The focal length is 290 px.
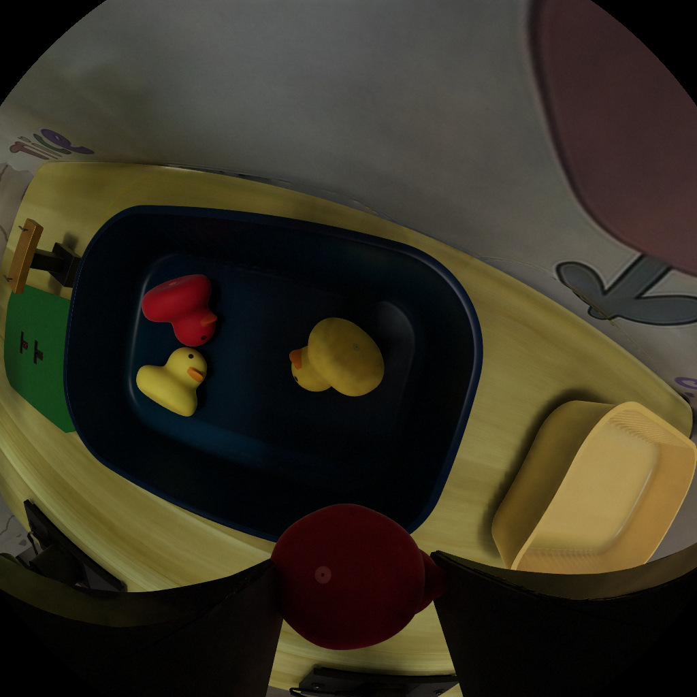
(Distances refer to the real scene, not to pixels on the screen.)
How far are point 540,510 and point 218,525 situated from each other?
238mm

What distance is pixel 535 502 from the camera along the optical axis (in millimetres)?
144

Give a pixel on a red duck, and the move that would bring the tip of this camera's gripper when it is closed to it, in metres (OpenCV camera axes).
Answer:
[372,591], offset (0.002, -0.013, -0.030)

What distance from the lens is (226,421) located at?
0.186 meters

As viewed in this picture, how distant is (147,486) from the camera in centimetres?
12.9

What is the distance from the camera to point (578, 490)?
18.4cm

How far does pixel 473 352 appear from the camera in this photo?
0.403 ft

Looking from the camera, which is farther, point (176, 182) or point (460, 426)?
point (176, 182)

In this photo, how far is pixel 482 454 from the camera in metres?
0.186

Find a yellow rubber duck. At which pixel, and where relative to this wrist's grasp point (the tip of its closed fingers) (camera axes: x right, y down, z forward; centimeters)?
[350,348], offset (-0.2, -6.8, 6.9)

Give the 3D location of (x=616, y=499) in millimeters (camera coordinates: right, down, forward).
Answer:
(280, 158, 184)

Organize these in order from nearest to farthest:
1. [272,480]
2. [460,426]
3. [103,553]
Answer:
[460,426] < [272,480] < [103,553]

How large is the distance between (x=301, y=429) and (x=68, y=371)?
6.61 inches

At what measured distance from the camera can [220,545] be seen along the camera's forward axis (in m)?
0.194

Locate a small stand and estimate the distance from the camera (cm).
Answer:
(68,260), 17.1 cm

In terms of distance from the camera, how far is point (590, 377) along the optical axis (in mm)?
182

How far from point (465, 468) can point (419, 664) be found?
307 millimetres

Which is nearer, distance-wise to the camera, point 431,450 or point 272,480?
point 431,450

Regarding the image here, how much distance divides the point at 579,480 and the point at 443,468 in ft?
0.595

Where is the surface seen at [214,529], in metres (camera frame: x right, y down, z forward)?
(-0.112, 0.151, 0.193)
